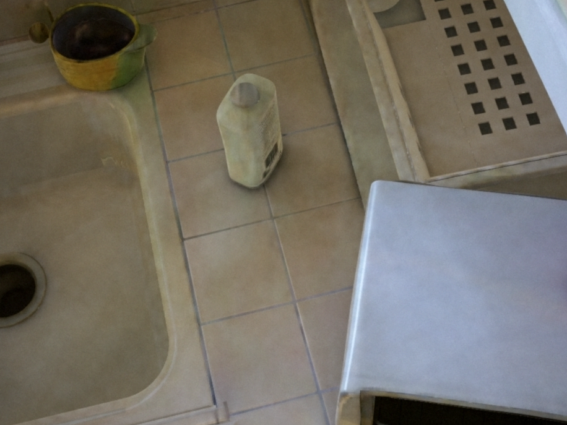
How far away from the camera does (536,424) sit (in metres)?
1.033

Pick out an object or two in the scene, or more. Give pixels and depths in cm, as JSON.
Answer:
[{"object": "white soap bottle", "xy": [257, 106], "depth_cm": 111.4}, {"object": "white dish rack", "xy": [446, 145], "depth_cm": 121.1}]

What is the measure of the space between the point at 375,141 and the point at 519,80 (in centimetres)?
20.4

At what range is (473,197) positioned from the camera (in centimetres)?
96.9

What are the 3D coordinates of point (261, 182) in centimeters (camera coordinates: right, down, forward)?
(-2.6, -3.7, 121.5)

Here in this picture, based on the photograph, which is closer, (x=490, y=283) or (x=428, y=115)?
(x=490, y=283)

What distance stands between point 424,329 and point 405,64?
1.554 ft

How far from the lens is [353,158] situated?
4.014ft

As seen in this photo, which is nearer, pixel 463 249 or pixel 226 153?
pixel 463 249

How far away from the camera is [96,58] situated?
1244 millimetres

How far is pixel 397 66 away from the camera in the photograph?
4.183ft

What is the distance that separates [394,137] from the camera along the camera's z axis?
3.591 feet

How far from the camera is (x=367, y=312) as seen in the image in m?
0.917

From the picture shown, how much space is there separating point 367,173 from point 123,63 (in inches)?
13.18

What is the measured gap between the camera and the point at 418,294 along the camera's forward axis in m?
0.921

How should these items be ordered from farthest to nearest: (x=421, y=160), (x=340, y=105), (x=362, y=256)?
(x=340, y=105)
(x=421, y=160)
(x=362, y=256)

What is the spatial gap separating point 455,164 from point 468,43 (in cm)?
18.2

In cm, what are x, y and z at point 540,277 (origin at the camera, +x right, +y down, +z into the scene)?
(23.5, 6.0, 92.2)
